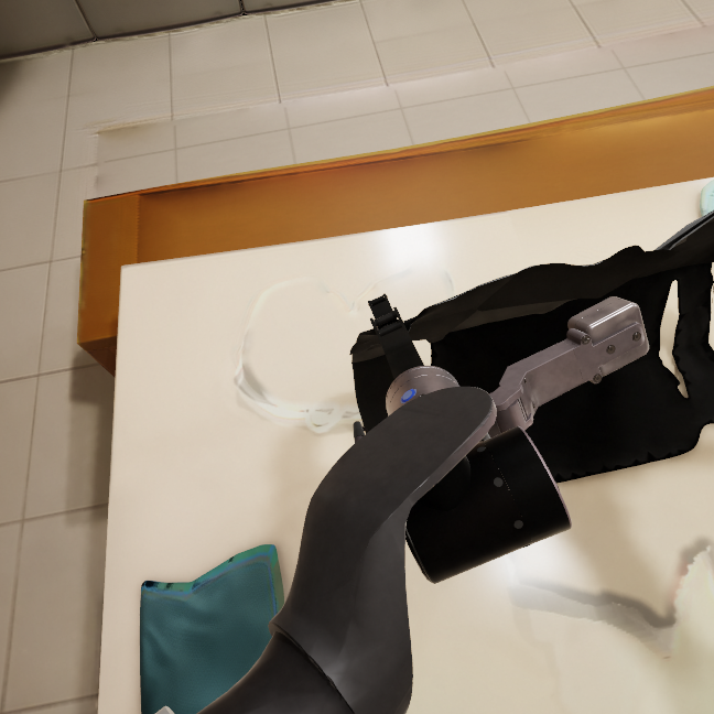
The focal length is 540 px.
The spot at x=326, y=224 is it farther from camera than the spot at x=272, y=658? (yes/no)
yes

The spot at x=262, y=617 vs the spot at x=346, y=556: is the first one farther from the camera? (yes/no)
yes

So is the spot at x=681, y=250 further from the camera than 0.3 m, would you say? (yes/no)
yes

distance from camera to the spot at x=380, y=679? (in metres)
0.213

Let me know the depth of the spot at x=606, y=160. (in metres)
1.347

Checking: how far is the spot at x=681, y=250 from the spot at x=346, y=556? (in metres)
0.692

